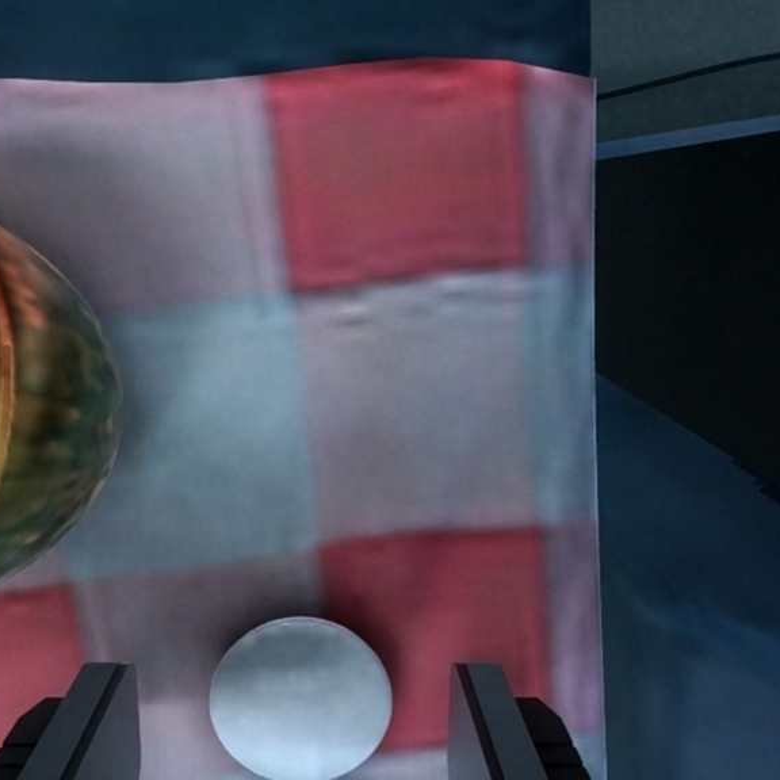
The lateral move that lines the hand up with the small white disc is 2 millimetres left.
In end-effector coordinates, the vertical delta from the gripper's pointing axis to the small white disc is 5 millimetres up.
From the current fingertip position, the surface at x=214, y=176 is reached by moving 11 millimetres left, 81 millimetres up and 16 millimetres forward.
Only counting the approach direction, the small white disc is forward of the fingertip plane by 8 millimetres.
Ignoring sideways offset, the surface at x=642, y=354 is ahead of the fingertips along the approach axis by 353 millimetres.
